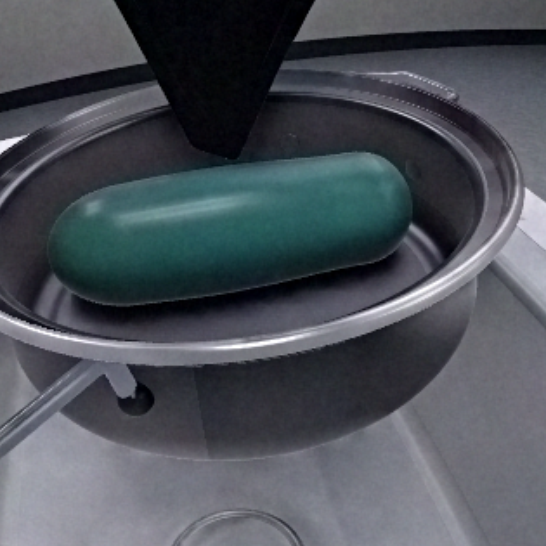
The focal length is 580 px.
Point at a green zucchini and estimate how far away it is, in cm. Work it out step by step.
Location: (205, 241)
Edges: (48, 258), (410, 198)
Size in the image = sqrt((410 - 48)**2 + (258 - 198)**2) = 367 px
Real size ~ 6.7 cm
Distance = focal length * real size / size in the image = 580 * 6.7 / 367 = 10.6 cm
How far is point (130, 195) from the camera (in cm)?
10.2
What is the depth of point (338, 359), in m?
0.071
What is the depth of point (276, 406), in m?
0.073
